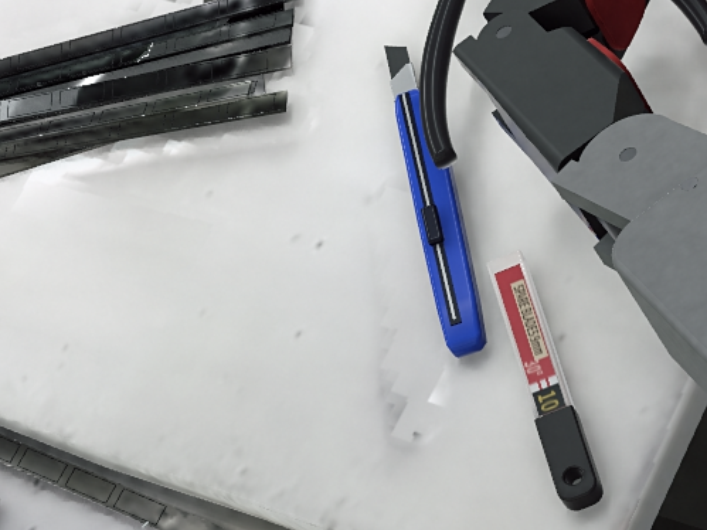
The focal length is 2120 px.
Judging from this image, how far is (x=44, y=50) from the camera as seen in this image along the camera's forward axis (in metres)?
0.91

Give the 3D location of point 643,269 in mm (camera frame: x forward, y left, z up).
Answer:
(615, -84, -1)

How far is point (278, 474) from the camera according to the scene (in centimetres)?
76.7

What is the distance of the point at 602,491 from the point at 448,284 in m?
0.10

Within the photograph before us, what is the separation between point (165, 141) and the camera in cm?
86.6

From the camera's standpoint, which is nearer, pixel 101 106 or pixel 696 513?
pixel 101 106

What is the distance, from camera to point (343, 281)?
799mm

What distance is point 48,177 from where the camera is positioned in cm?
87.9

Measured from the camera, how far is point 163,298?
82.6 cm

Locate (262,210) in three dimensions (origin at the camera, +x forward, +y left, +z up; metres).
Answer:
(0.830, 0.036, 0.021)

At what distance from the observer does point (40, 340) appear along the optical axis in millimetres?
837

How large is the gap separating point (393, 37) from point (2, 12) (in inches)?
7.65

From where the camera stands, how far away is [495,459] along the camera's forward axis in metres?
0.74

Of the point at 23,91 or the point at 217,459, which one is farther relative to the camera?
the point at 23,91

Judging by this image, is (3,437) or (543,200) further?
(3,437)

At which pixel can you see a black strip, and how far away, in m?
(227, 51), 0.874 m

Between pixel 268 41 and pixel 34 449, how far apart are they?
191 mm
